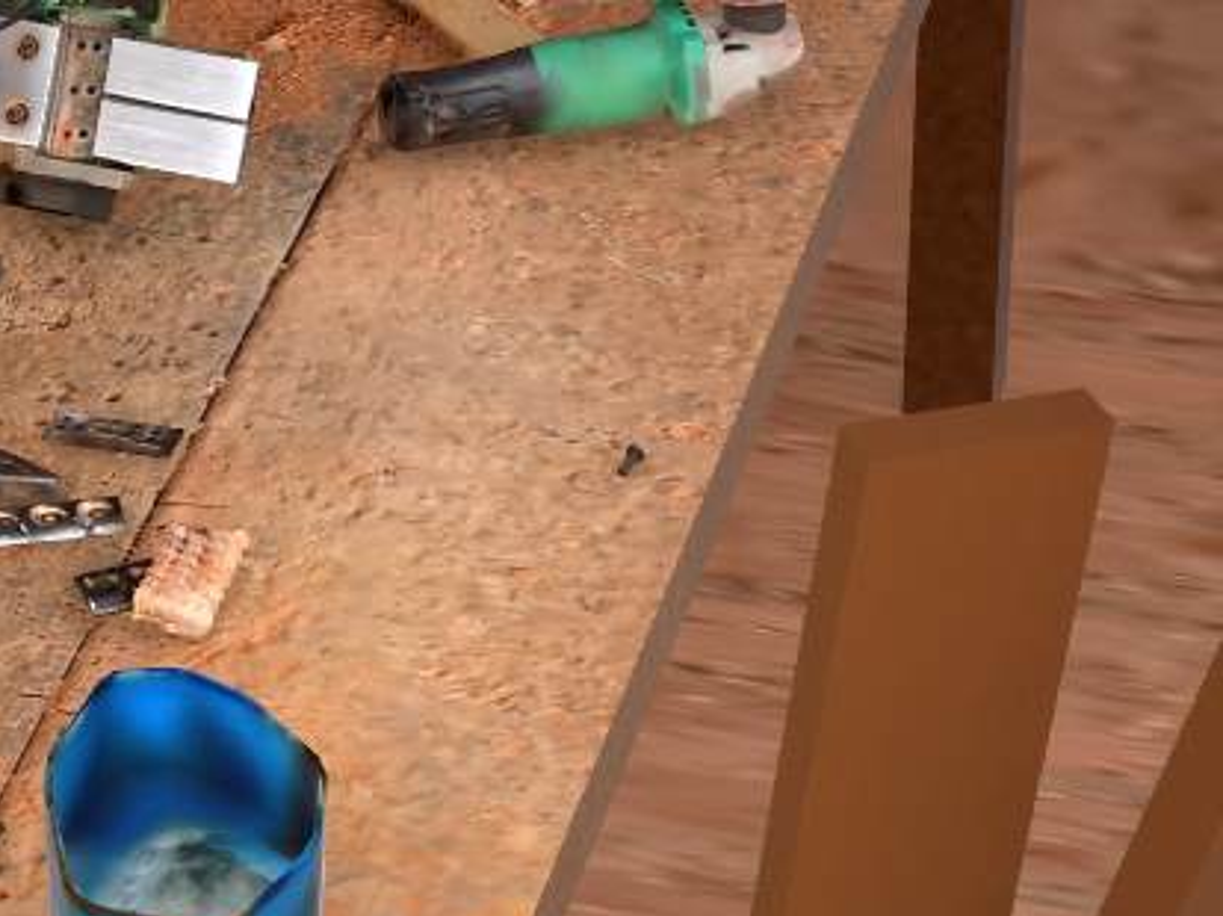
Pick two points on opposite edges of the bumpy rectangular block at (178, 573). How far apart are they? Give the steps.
Real size ≈ 4.7 cm
Edge pixels: (153, 562), (224, 594)
Size in the image = √((224 − 153)² + (594 − 562)²) = 78 px
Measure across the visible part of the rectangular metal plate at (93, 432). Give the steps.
Real size ≈ 8.5 cm
Edge pixels: (47, 426), (176, 443)
Size in the image = √((176 − 47)² + (443 − 426)²) = 130 px
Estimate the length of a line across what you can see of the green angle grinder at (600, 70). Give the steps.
Real size ≈ 29.2 cm
Edge pixels: (378, 90), (803, 53)
Size in the image = √((803 − 378)² + (90 − 53)²) = 427 px
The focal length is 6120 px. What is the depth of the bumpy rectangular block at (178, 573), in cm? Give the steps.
Distance = focal length × real size ÷ size in the image = 6120 × 4.7 ÷ 78 = 368.8 cm
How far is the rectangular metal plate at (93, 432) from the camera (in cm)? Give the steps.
Distance = focal length × real size ÷ size in the image = 6120 × 8.5 ÷ 130 = 400.2 cm
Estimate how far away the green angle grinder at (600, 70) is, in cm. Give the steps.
Distance = focal length × real size ÷ size in the image = 6120 × 29.2 ÷ 427 = 418.5 cm
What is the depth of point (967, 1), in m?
5.249
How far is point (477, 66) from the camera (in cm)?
415.6
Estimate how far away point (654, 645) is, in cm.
371.4
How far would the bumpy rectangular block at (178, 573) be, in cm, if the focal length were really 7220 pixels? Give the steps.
Distance = focal length × real size ÷ size in the image = 7220 × 4.7 ÷ 78 = 435.1 cm
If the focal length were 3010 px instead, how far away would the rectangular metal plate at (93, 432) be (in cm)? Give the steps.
Distance = focal length × real size ÷ size in the image = 3010 × 8.5 ÷ 130 = 196.8 cm
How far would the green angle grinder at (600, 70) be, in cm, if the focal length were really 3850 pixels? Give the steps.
Distance = focal length × real size ÷ size in the image = 3850 × 29.2 ÷ 427 = 263.3 cm
